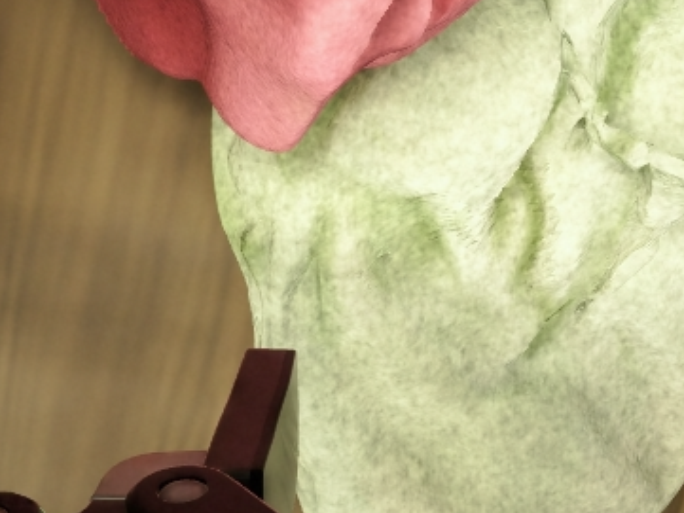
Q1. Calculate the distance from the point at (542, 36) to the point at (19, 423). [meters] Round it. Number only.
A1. 0.21

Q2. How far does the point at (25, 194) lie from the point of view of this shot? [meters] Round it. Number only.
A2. 0.35

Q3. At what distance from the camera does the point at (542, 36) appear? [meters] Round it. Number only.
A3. 0.31

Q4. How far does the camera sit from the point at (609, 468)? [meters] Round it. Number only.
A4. 0.35

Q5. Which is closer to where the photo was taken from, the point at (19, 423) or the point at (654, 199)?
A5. point at (654, 199)

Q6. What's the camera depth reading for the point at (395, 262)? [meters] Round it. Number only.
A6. 0.33

